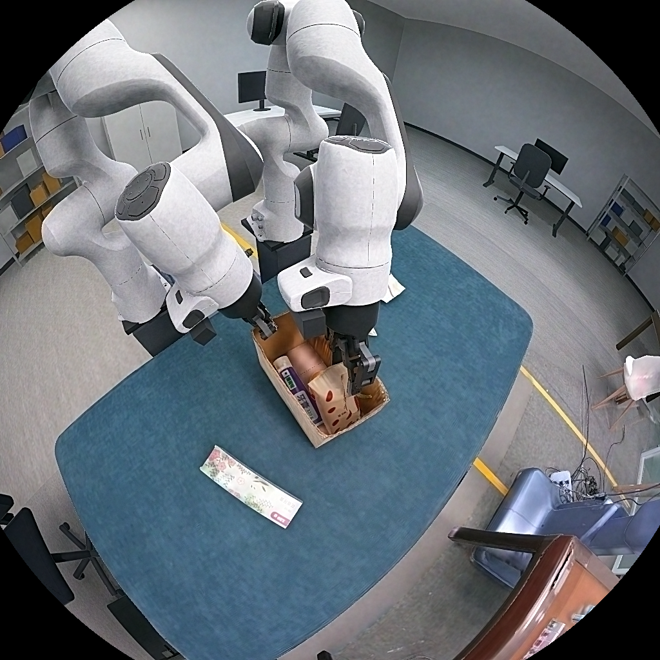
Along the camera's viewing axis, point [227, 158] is 9.4 inches out.
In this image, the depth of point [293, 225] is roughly 30.4 inches.
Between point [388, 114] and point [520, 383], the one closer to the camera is point [388, 114].
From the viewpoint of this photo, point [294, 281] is 11.0 inches away.
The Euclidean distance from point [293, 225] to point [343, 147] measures 24.0 inches.
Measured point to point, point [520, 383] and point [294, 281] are 72.8 inches apart.
